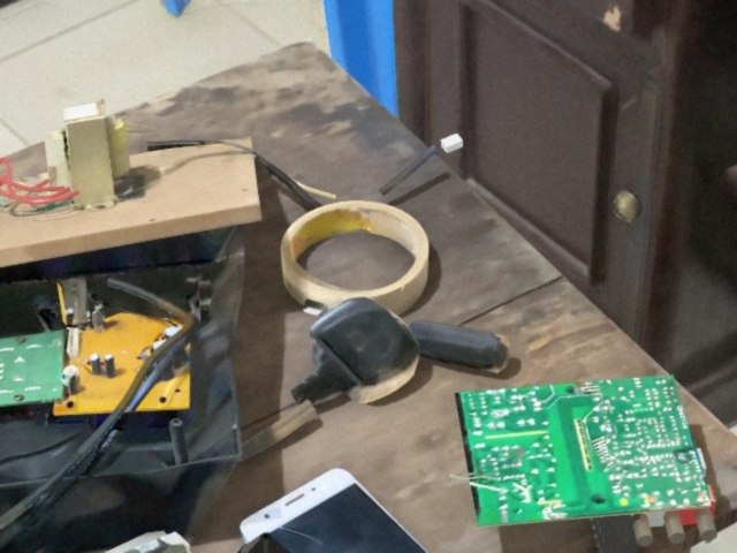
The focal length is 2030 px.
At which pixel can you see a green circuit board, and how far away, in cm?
(562, 457), 104.3 cm

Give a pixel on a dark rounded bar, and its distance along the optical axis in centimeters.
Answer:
(465, 350), 113.5 centimeters

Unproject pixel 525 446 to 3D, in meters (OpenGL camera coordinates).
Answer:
(0.081, -0.088, -1.049)

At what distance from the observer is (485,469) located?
1.038 m

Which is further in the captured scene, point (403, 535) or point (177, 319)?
point (177, 319)

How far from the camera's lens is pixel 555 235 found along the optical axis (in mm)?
1727

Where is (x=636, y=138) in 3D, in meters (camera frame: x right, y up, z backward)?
(0.208, 0.107, -1.578)

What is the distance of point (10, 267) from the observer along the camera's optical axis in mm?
1159

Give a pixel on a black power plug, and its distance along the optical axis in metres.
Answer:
(372, 363), 1.125 metres

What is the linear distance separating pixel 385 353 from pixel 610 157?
53.1 cm

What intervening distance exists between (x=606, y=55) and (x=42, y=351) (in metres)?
0.618

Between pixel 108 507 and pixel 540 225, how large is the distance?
778 millimetres

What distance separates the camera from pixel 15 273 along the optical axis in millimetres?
1163

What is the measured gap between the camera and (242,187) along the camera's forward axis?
116.7cm

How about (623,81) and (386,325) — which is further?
(623,81)

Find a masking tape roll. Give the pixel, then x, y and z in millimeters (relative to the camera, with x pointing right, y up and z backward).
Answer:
(362, 210), at (-4, 40, -1227)

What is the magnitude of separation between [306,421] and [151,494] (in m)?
0.116

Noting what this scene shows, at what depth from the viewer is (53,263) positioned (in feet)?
3.812

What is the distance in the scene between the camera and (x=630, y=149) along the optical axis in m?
1.590

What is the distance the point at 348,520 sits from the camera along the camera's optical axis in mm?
1056

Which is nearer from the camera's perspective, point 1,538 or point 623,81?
point 1,538
